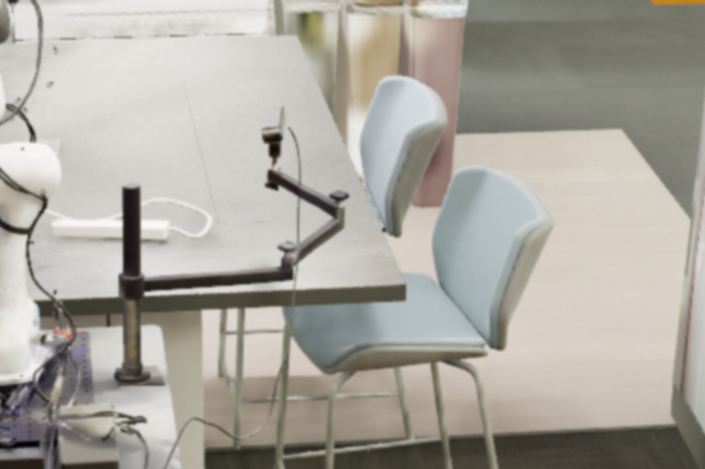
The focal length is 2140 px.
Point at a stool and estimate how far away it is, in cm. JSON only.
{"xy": [494, 217], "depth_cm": 516.5}
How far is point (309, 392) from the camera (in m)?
6.169
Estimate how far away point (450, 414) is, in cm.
605.7
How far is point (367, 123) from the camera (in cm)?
594.8
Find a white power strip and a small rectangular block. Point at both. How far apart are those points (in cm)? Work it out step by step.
White power strip: pixel (76, 229), depth ≈ 459.0 cm
Small rectangular block: pixel (78, 447), depth ≈ 358.5 cm
Difference in the image plane ≈ 47.8 cm
Depth difference = 459.0 - 358.5 = 100.5 cm
Total distance = √(difference in the image plane² + depth difference²) = √(47.8² + 100.5²) = 111.3 cm
